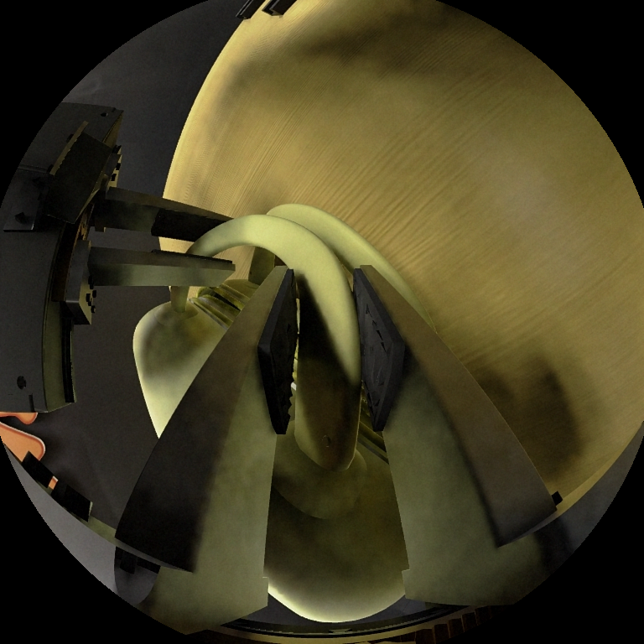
| lens-to-point (550, 413) distance | 9.3 centimeters. |
| point (466, 428) depth | 2.0 centimeters. |
| closest to lens, point (459, 490) or point (208, 168) | Point (459, 490). |
| depth to point (147, 221) | 9.3 centimeters. |
| camera range to point (159, 220) | 9.3 centimeters. |
